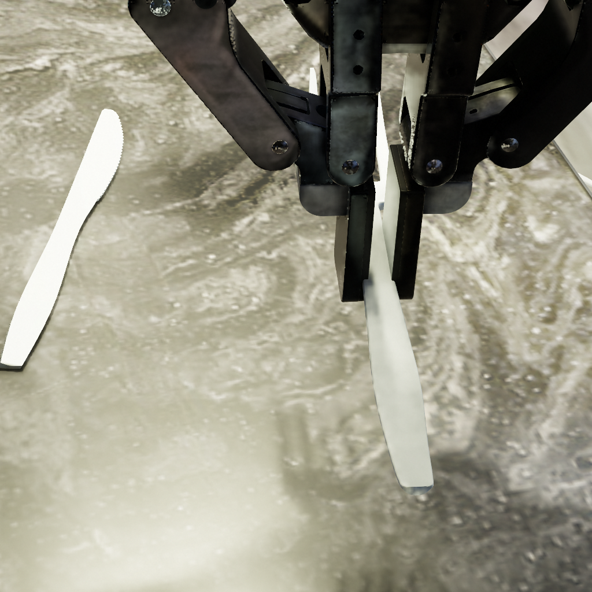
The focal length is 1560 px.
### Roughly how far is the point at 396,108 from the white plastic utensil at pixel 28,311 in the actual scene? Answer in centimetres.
21.0 cm

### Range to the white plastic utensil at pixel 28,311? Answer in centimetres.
56.4 cm

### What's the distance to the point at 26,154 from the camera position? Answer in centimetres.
65.6 cm

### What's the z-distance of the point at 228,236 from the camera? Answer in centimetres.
61.0 cm

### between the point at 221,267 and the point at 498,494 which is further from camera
the point at 221,267

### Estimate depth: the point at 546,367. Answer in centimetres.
54.8 cm

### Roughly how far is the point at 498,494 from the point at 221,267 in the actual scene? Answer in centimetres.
15.3 cm

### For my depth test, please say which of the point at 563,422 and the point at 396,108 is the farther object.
the point at 396,108

